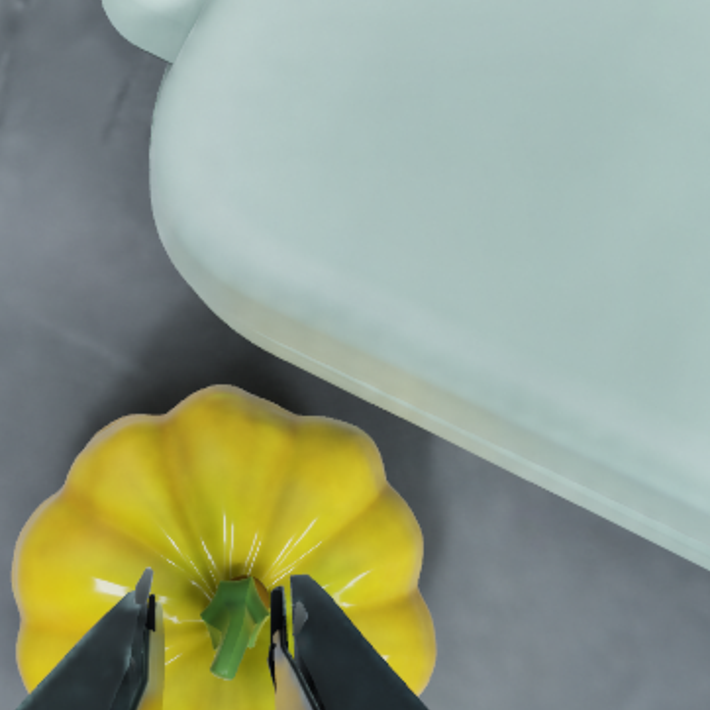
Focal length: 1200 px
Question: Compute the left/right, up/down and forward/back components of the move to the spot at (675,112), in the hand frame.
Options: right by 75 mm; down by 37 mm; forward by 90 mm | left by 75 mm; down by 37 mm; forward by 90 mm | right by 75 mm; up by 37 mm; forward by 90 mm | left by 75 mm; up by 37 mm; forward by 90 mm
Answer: right by 75 mm; up by 37 mm; forward by 90 mm

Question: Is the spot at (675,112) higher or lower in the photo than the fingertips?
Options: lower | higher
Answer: higher

